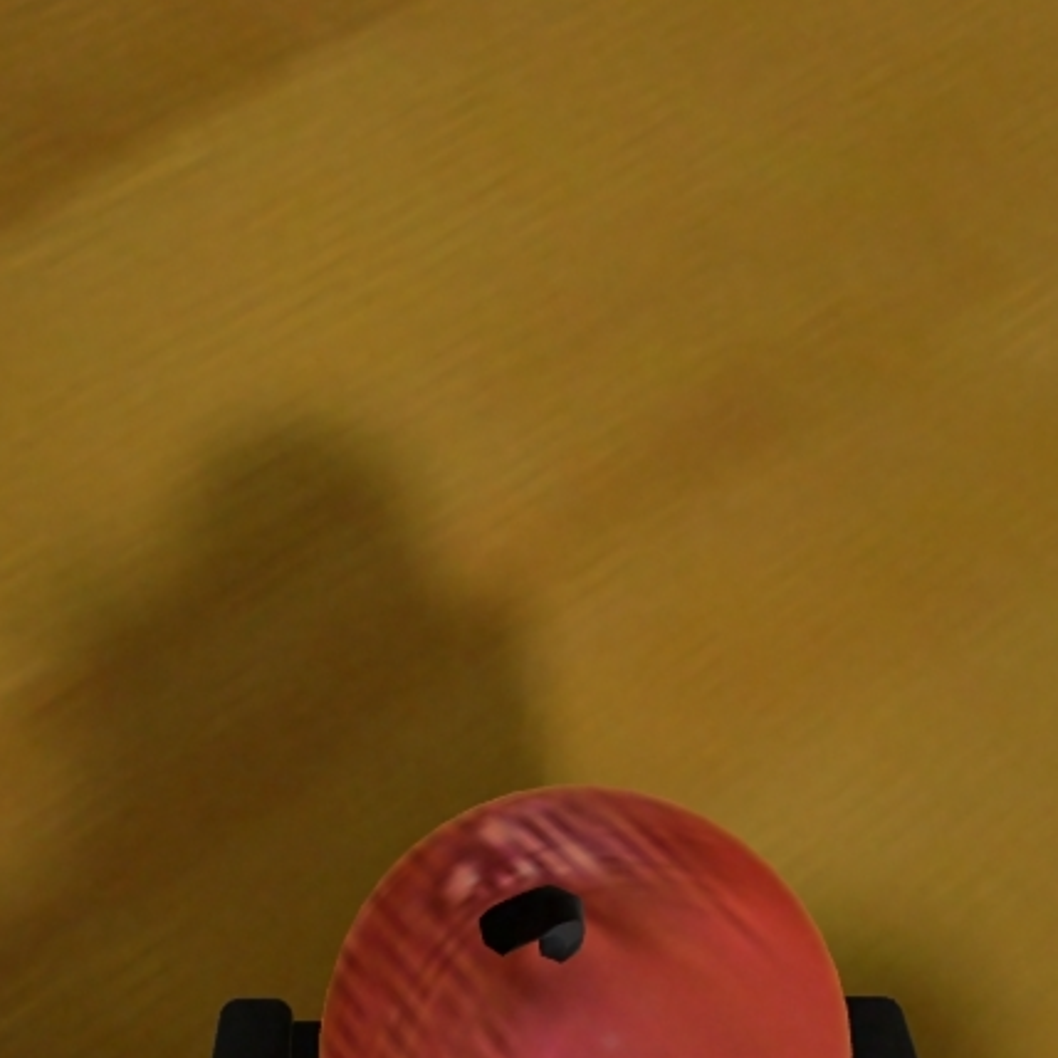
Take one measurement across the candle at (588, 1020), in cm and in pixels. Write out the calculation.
True span ≈ 2.5 cm
Edge pixels: (321, 1020), (847, 1020)
Span in the image = 847 − 321 = 526 px
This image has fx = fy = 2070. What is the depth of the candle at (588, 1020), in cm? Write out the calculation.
Distance from the camera = focal length × true span ÷ span in the image = 2070 × 2.5 ÷ 526 = 9.8 cm
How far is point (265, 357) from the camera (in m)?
0.234
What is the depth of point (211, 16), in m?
0.253
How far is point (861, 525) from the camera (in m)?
0.226
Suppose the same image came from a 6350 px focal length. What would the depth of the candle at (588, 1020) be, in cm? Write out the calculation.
Distance from the camera = focal length × true span ÷ span in the image = 6350 × 2.5 ÷ 526 = 30.2 cm
